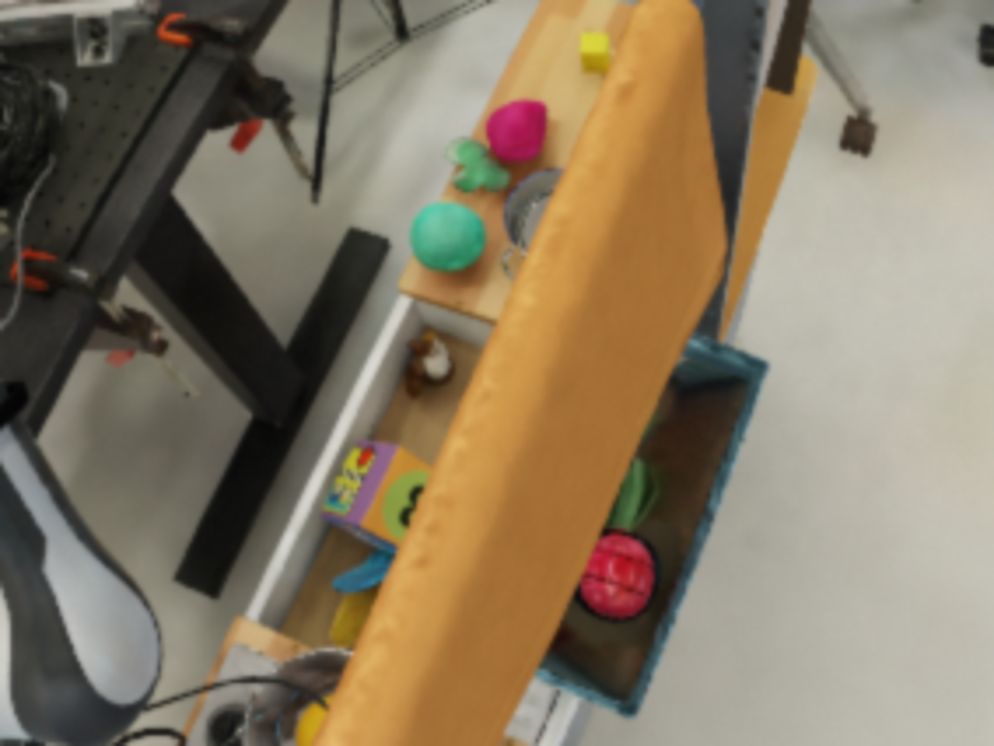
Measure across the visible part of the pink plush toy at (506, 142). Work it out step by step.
True size ≈ 11.0 cm
Opposite edges: (451, 183), (545, 114)
Apparent size = √((545 − 451)² + (183 − 114)²) = 117 px
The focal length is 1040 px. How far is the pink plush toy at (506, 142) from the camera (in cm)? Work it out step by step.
Depth = focal length × true size ÷ apparent size = 1040 × 11.0 ÷ 117 = 97.8 cm
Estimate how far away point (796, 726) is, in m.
1.303
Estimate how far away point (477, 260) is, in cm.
93.0
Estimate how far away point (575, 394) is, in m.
0.369
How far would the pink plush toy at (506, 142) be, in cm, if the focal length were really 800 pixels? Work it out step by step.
Depth = focal length × true size ÷ apparent size = 800 × 11.0 ÷ 117 = 75.2 cm
